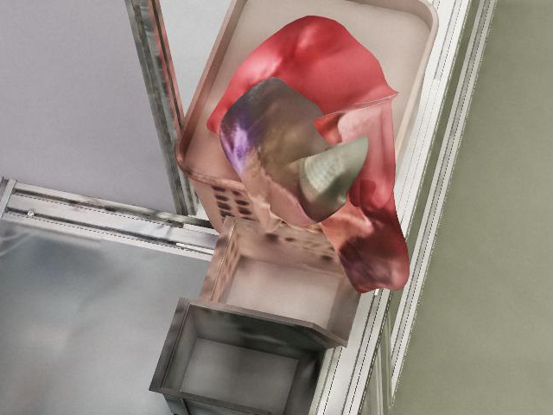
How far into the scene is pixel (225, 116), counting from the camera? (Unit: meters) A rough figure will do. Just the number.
2.0

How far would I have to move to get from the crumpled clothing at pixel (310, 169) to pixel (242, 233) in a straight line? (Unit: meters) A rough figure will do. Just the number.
0.2

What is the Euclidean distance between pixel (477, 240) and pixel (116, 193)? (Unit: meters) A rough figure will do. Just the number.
1.0

